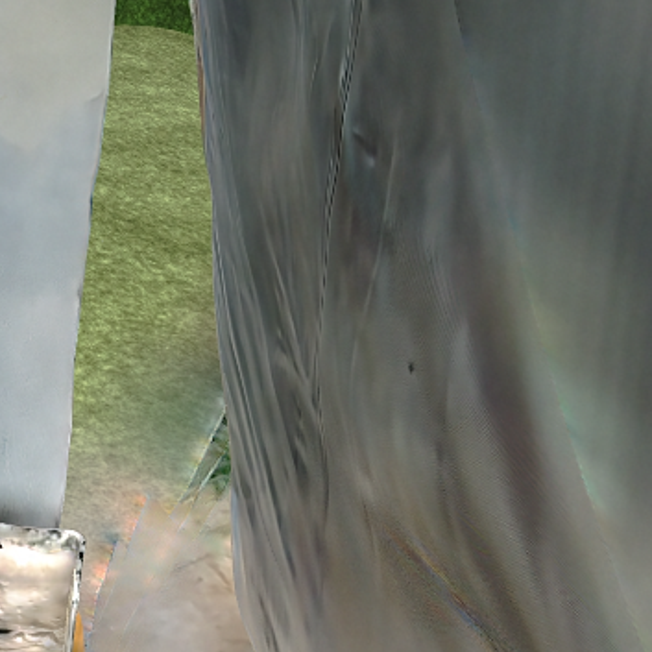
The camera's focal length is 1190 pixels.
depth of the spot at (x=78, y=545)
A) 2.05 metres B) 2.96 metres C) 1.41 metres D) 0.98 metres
C
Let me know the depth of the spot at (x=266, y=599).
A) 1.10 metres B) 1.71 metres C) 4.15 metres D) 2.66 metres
B
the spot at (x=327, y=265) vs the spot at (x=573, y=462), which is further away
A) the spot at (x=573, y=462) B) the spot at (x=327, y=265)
B
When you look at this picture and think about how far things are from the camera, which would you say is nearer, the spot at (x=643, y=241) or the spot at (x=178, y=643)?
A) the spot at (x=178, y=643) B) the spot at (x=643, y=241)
B
